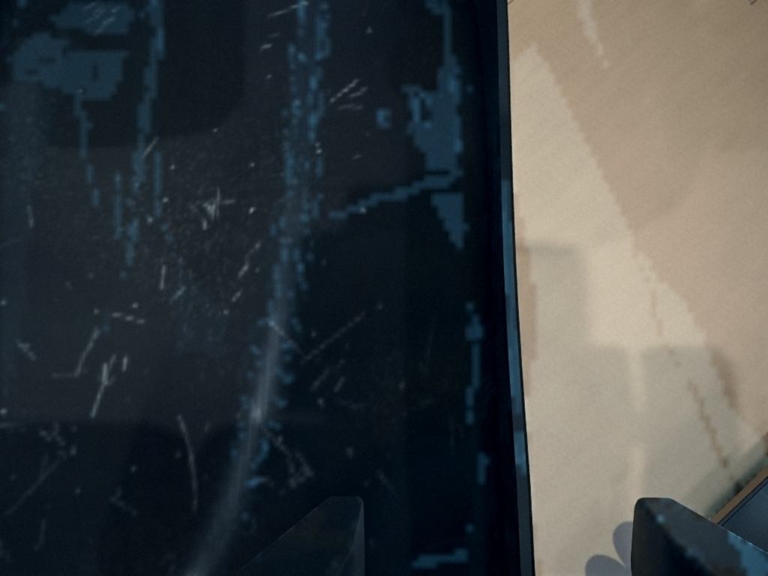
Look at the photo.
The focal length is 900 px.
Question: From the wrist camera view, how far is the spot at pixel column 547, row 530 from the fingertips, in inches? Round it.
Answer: 13 in

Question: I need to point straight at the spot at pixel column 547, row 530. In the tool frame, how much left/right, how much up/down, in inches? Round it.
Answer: right: 2 in and down: 6 in

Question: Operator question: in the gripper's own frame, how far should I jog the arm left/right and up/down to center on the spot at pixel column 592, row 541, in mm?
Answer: right: 71 mm and down: 165 mm

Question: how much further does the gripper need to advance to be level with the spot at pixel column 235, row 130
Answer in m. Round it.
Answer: 0.08 m

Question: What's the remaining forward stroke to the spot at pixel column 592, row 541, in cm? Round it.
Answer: 27 cm

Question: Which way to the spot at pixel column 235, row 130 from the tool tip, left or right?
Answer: left

